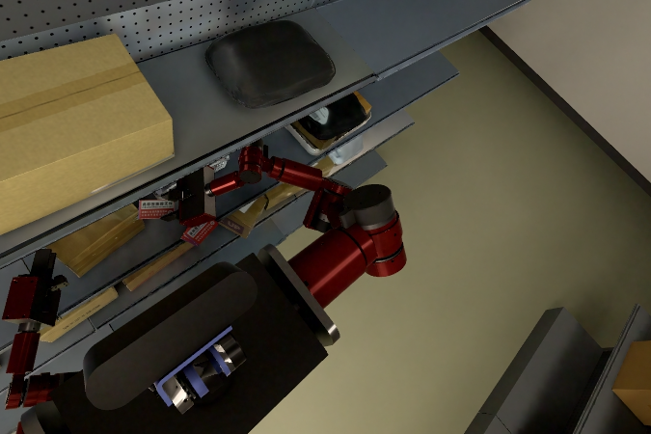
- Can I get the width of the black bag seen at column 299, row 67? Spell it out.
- two hundred sixty-six millimetres
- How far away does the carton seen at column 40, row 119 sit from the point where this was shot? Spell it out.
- five hundred fifty-eight millimetres
